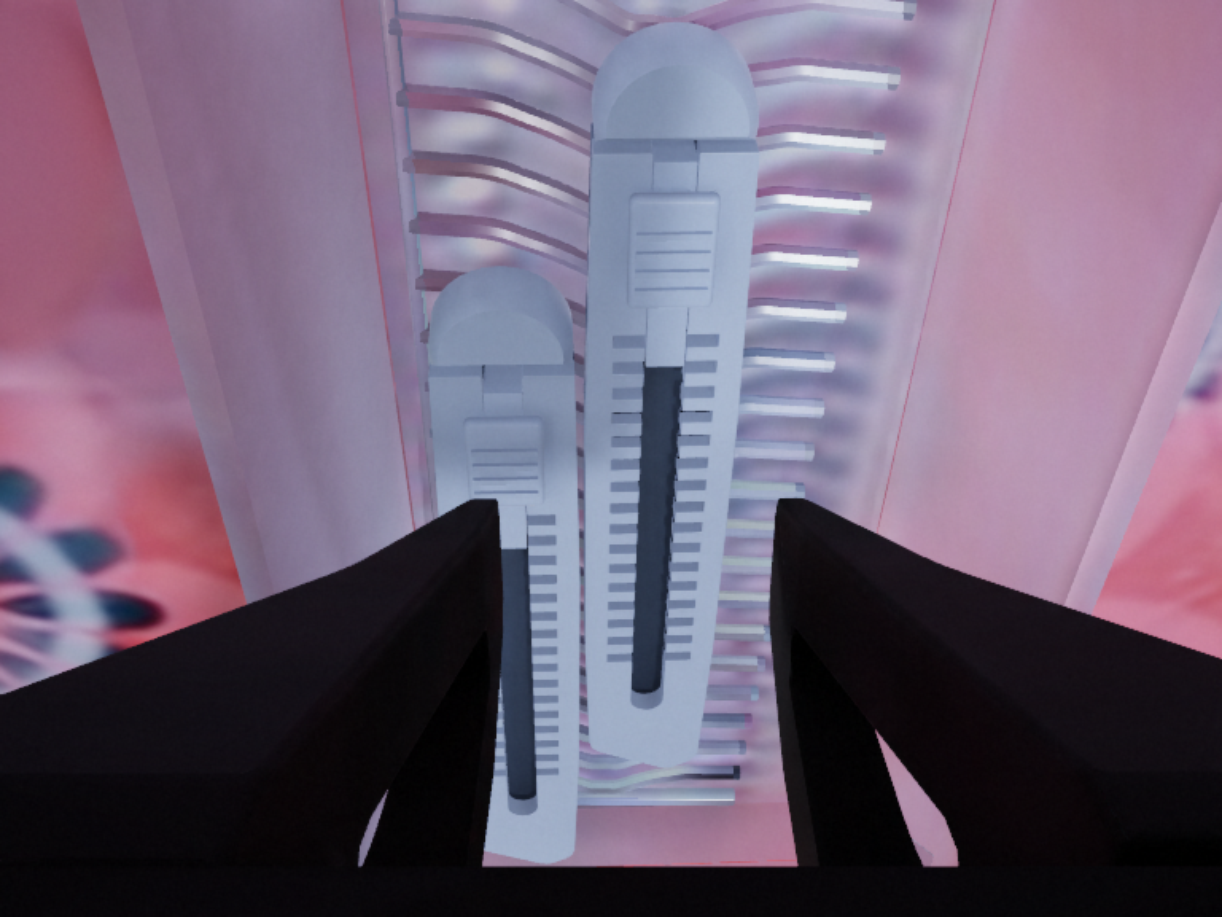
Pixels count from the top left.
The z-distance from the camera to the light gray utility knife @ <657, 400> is 8 in.
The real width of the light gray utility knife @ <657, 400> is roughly 1 in.
